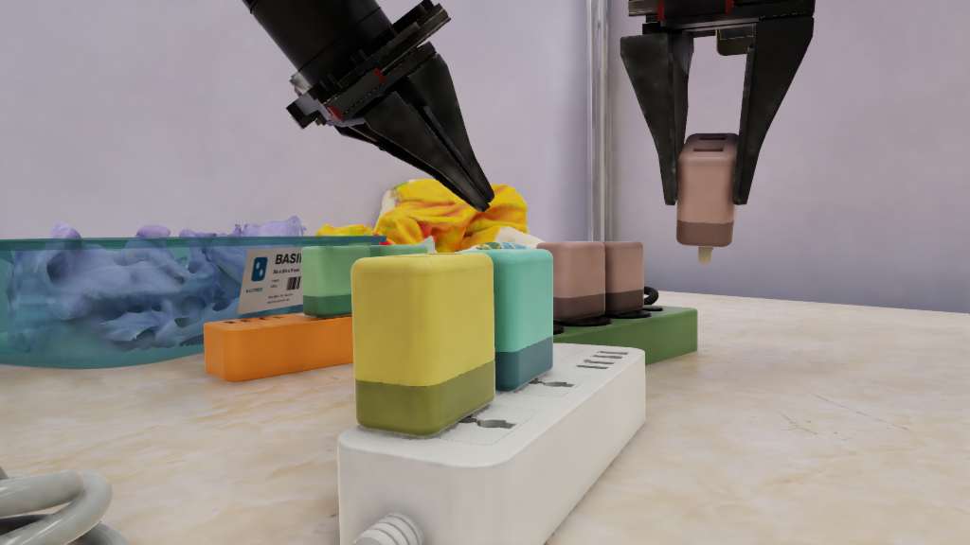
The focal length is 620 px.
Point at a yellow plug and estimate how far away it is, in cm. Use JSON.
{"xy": [430, 329], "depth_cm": 15.7}
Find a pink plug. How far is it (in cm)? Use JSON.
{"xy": [712, 214], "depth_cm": 29.4}
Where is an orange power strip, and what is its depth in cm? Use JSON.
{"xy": [263, 350], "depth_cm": 37.4}
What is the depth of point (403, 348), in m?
0.158
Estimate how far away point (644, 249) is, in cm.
103.4
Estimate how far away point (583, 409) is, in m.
0.194
